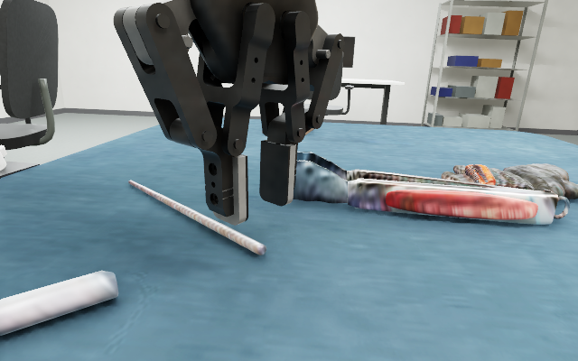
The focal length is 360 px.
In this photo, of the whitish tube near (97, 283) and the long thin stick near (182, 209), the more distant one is the long thin stick.
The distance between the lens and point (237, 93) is 16 cm.
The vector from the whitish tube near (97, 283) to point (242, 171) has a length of 8 cm.
